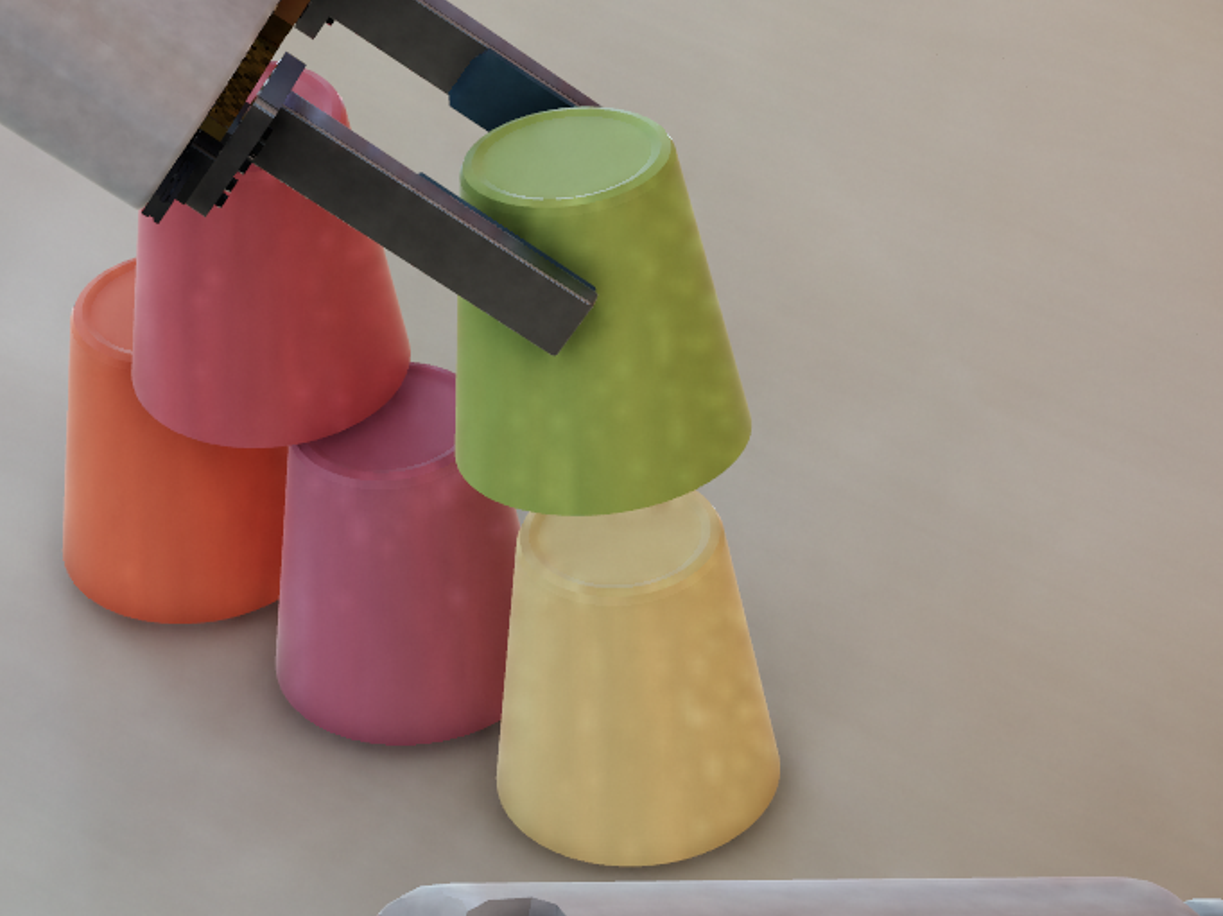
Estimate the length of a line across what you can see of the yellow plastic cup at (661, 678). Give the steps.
Physical span ≈ 6.7 cm
Opposite edges: (503, 699), (756, 666)
Span in the image = sqrt((756 - 503)^2 + (699 - 666)^2) = 255 px
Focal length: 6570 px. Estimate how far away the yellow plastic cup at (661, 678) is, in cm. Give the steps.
Distance from the camera = focal length * physical span / span in the image = 6570 * 6.7 / 255 = 172.6 cm
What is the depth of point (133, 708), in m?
1.80
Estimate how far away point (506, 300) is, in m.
1.61
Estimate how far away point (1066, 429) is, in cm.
186.4
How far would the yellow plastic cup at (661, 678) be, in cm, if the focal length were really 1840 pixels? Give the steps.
Distance from the camera = focal length * physical span / span in the image = 1840 * 6.7 / 255 = 48.3 cm
